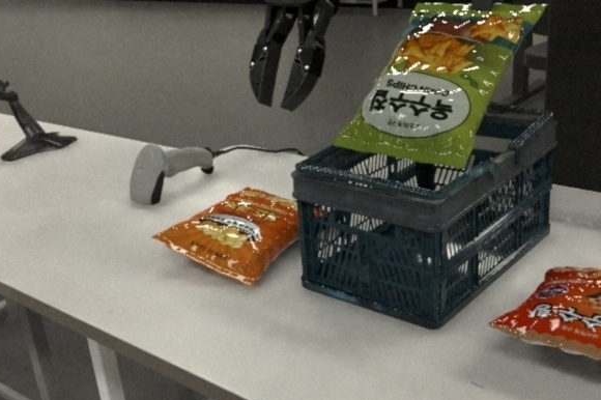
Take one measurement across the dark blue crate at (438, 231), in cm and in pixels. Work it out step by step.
Real size ≈ 33.8 cm
Edges: (301, 259), (550, 192)
Size in the image = √((550 - 301)² + (259 - 192)²) = 258 px
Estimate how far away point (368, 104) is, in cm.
91.0
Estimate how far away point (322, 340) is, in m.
0.875
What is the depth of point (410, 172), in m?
1.117
